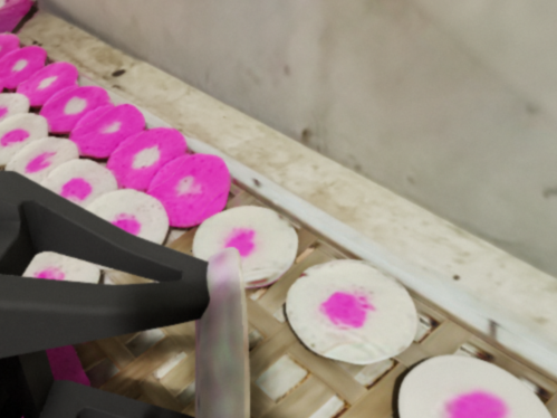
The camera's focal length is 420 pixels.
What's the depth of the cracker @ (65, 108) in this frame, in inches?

18.6 in

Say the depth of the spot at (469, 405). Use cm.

24.9 cm

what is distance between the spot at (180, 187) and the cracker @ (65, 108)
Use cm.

20.0 cm

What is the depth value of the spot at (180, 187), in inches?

15.0 in

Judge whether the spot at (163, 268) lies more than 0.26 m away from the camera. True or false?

False

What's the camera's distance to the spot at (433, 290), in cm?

30.7 cm

